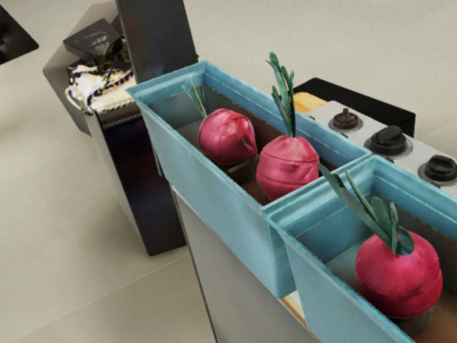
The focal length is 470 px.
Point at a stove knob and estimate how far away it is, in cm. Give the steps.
Pixel: (389, 137)
Edge pixels: (370, 147), (405, 136)
Size in pixels = sqrt((405 - 370)**2 + (147 - 136)**2) = 37 px
True size ~ 4.6 cm
Distance = focal length * true size / size in pixels = 470 * 4.6 / 37 = 58.4 cm
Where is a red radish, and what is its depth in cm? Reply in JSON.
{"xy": [233, 142], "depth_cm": 42.3}
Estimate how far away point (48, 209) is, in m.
1.612
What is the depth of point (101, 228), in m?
1.485
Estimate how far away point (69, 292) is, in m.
1.289
